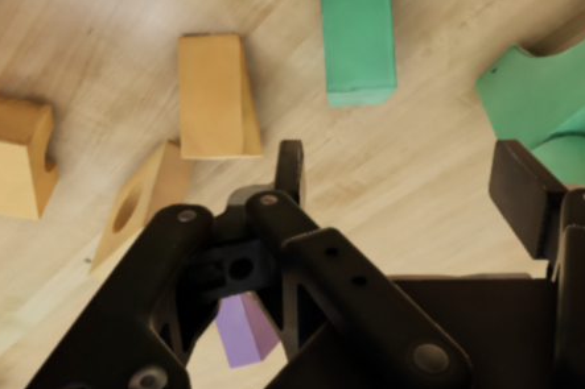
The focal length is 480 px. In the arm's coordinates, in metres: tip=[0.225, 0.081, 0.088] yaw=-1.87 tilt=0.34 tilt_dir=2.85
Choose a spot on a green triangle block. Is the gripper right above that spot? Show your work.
Green triangle block: at (363, 28)
Spot straight below the gripper: (363, 2)
Error right in the picture: about 0.000 m
Error up in the picture: about -0.009 m
Picture right, in the arm's axes = (cos(yaw), sin(yaw)) = (cos(-1.87), sin(-1.87)) = (-0.295, -0.956)
Picture up, in the arm's axes = (-sin(yaw), cos(yaw)) = (0.956, -0.295)
Move = error right * picture right + error up * picture up = 0.000 * (-0.295, -0.956) + (-0.009) * (0.956, -0.295) = (-0.009, 0.003) m
Target = tip + move = (0.225, 0.081) + (-0.009, 0.003) = (0.216, 0.084) m
Distance to move = sqrt((-0.009)^2 + 0.003^2) = 0.009 m
Lined up (within 0.02 m)? 0.009 < 0.02, so yes
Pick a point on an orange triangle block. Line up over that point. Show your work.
Orange triangle block: at (219, 96)
Spot straight below the gripper: (363, 2)
Error right in the picture: about -0.081 m
Error up in the picture: about -0.056 m
Picture right, in the arm's axes = (cos(yaw), sin(yaw)) = (cos(-1.87), sin(-1.87)) = (-0.295, -0.956)
Picture up, in the arm's axes = (-sin(yaw), cos(yaw)) = (0.956, -0.295)
Move = error right * picture right + error up * picture up = -0.081 * (-0.295, -0.956) + (-0.056) * (0.956, -0.295) = (-0.030, 0.094) m
Target = tip + move = (0.225, 0.081) + (-0.030, 0.094) = (0.195, 0.175) m
Distance to move = sqrt((-0.030)^2 + 0.094^2) = 0.099 m
Lined up to begin with (within 0.02 m)? 0.099 >= 0.02, so no
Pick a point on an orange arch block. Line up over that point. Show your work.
Orange arch block: at (20, 187)
Spot straight below the gripper: (363, 2)
Error right in the picture: about -0.217 m
Error up in the picture: about -0.120 m
Picture right, in the arm's axes = (cos(yaw), sin(yaw)) = (cos(-1.87), sin(-1.87)) = (-0.295, -0.956)
Picture up, in the arm's axes = (-sin(yaw), cos(yaw)) = (0.956, -0.295)
Move = error right * picture right + error up * picture up = -0.217 * (-0.295, -0.956) + (-0.120) * (0.956, -0.295) = (-0.051, 0.243) m
Target = tip + move = (0.225, 0.081) + (-0.051, 0.243) = (0.174, 0.324) m
Distance to move = sqrt((-0.051)^2 + 0.243^2) = 0.248 m
Lined up to begin with (within 0.02 m)? 0.248 >= 0.02, so no
